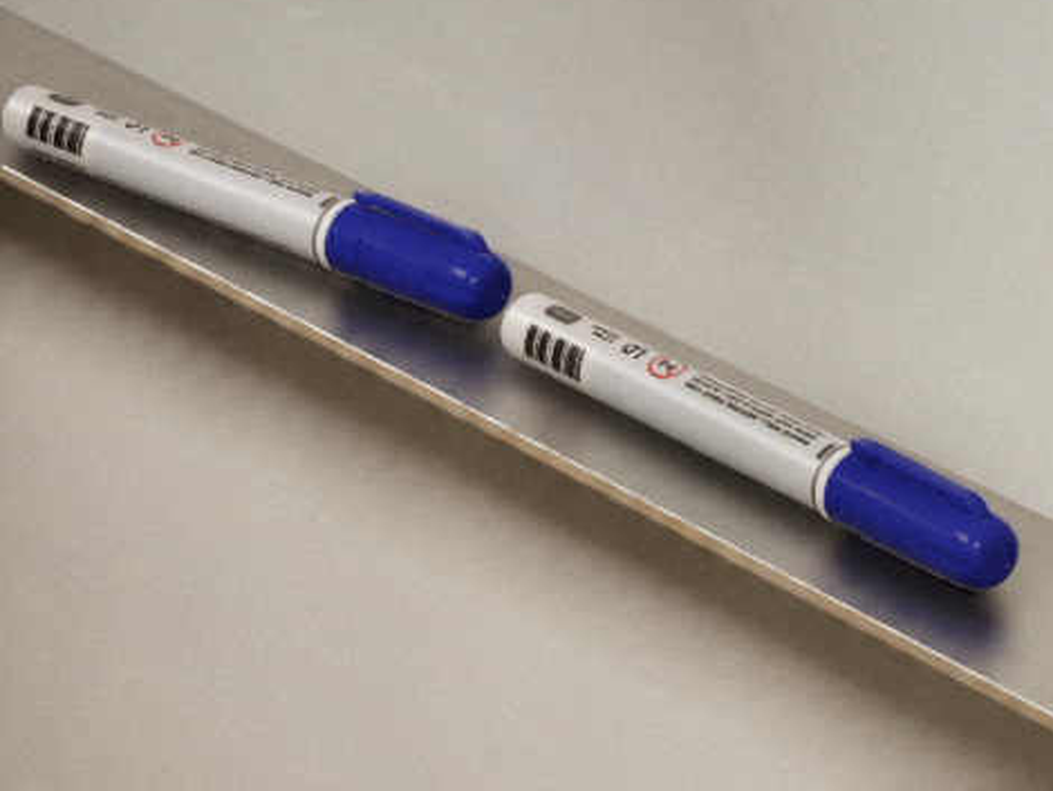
distance from the blue cap at (948, 518) to the blue marker at (769, 435) is roughly 0.05 m
To fit around the blue cap at (948, 518), the fingers should spread 0.02 m.
The distance between the lens and the blue marker at (769, 435) is 1.19 m.
At full length, the blue cap at (948, 518) measures close to 0.03 m.
